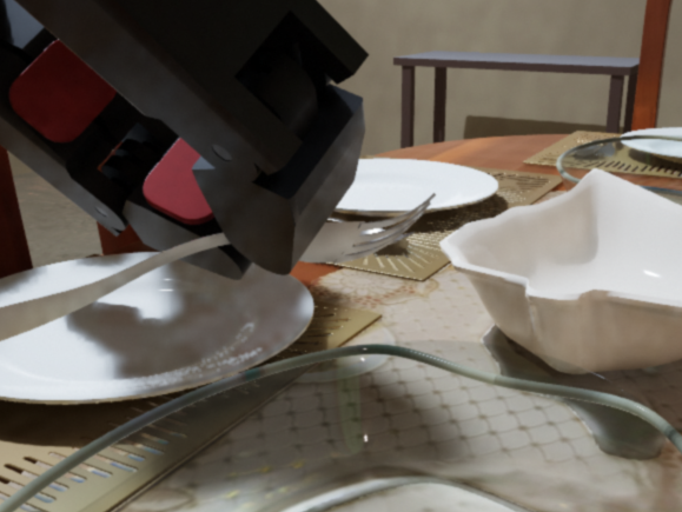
Question: How far do you reckon the white ceramic serving dish at (589,297) is from pixel (218,208), in m? A rough figure will do.
Answer: 0.28 m.

Question: So how far away from us is the white ceramic serving dish at (589,297) in this picture, in m? A rough figure will do.
Answer: 0.45 m.

Question: What's the distance from my viewpoint to pixel (71,120), in m? A rough figure will do.
Answer: 0.28 m.

Question: Compute the depth of pixel (620,192) in camera coordinates. In m, please. A rough figure will do.
Answer: 0.68 m.

